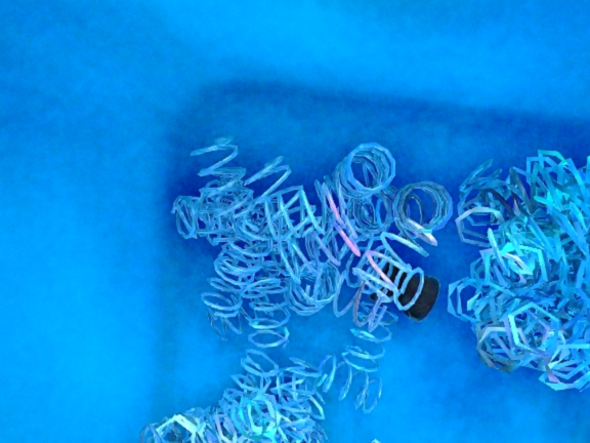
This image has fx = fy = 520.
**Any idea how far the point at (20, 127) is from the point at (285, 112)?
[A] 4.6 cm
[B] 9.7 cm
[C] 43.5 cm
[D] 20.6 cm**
A

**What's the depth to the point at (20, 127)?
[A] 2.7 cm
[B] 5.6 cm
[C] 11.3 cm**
B

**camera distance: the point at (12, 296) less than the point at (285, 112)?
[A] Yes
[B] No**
A

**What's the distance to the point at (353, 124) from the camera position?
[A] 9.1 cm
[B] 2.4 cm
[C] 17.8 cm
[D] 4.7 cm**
A

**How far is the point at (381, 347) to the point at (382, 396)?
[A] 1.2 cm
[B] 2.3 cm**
A

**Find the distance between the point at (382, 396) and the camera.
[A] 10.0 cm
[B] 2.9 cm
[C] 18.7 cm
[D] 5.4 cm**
A

